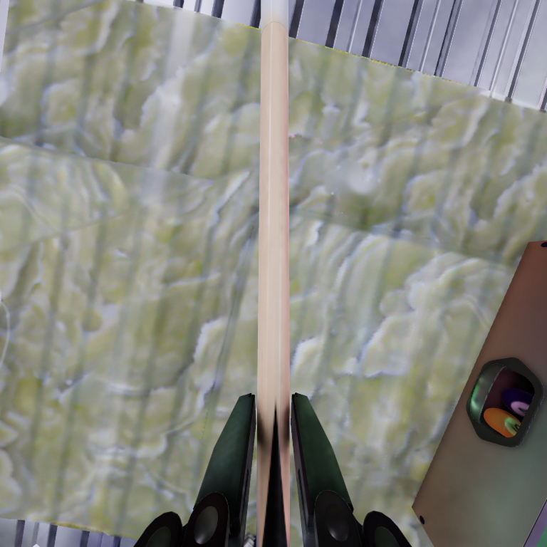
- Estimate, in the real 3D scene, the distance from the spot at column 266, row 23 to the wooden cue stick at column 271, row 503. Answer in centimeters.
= 20.2
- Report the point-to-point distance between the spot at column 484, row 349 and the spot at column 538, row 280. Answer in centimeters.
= 8.9
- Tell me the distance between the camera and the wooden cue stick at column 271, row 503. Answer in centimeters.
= 7.4
